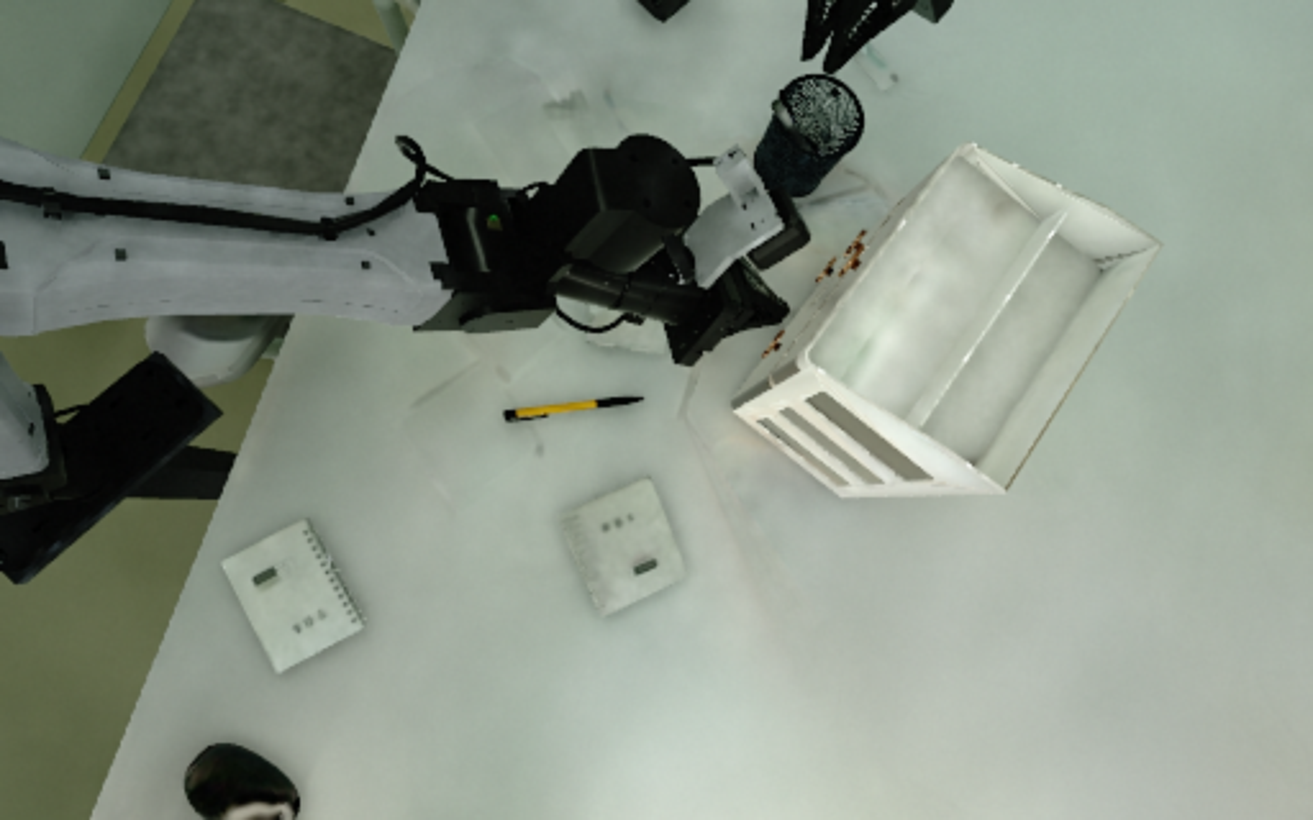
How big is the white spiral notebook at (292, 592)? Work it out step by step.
Physical span ≈ 11.1 cm
Edge pixels: (264, 538), (322, 648)
Apparent span = √((322 - 264)² + (648 - 538)²) = 124 px
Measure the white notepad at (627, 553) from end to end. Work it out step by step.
Physical span ≈ 10.3 cm
Edge pixels: (602, 496), (646, 596)
Apparent span = √((646 - 602)² + (596 - 496)²) = 109 px
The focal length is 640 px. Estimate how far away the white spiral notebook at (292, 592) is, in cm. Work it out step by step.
Depth = focal length × physical span / apparent span = 640 × 11.1 / 124 = 57.3 cm
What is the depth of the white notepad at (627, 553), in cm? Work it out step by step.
Depth = focal length × physical span / apparent span = 640 × 10.3 / 109 = 60.5 cm
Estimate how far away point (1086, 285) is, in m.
0.49
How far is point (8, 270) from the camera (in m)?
0.22
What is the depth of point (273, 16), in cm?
93.5
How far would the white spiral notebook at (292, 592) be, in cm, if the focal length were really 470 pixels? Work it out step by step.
Depth = focal length × physical span / apparent span = 470 × 11.1 / 124 = 42.1 cm
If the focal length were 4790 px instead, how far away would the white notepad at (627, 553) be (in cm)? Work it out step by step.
Depth = focal length × physical span / apparent span = 4790 × 10.3 / 109 = 452.6 cm
